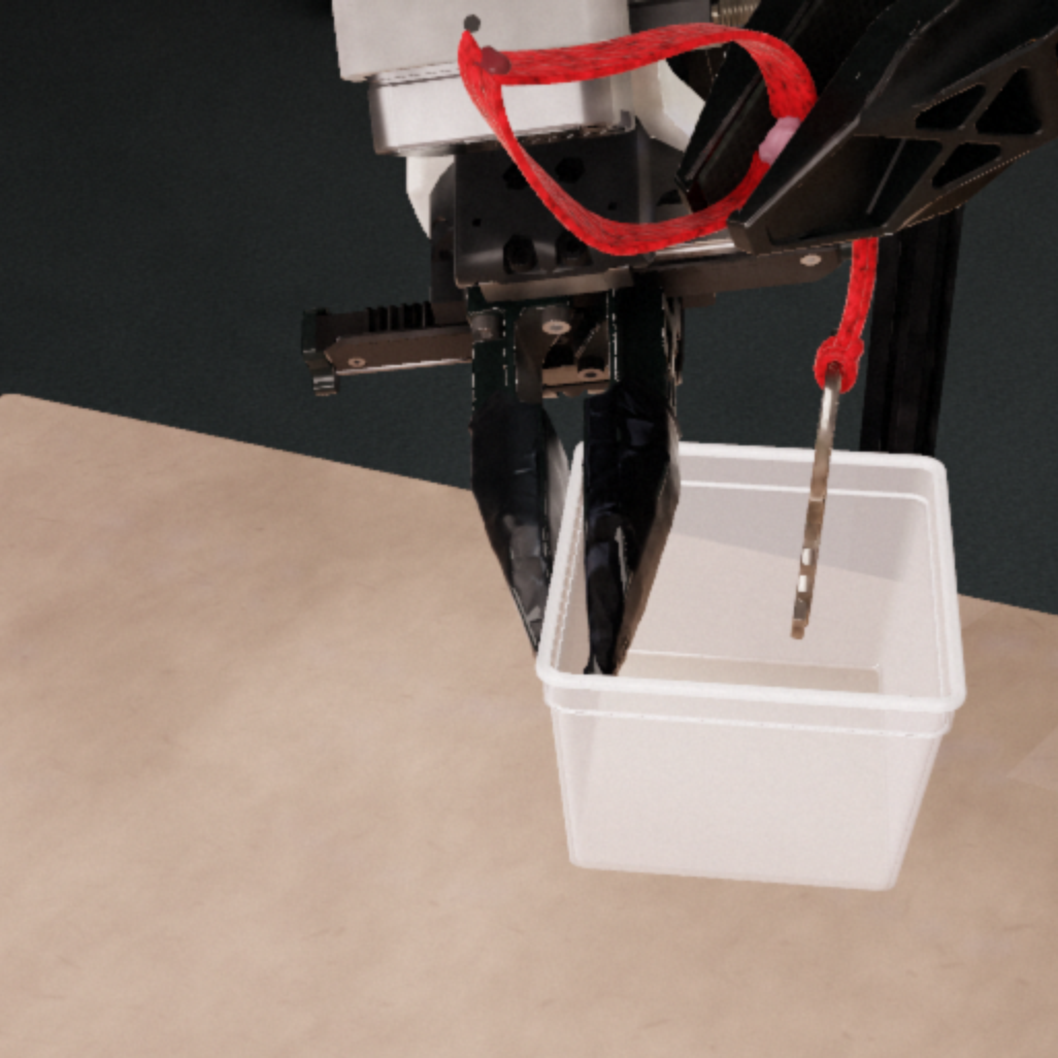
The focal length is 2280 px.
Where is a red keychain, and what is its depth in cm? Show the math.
Location: (574, 64)
Edges: (635, 33), (643, 253)
Apparent size = √((643 - 635)² + (253 - 33)²) = 220 px
Real size ≈ 2.7 cm
Distance from the camera = focal length · real size / apparent size = 2280 · 2.7 / 220 = 28.0 cm
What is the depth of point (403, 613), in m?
0.695
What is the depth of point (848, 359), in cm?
32.2
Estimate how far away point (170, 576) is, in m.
0.716
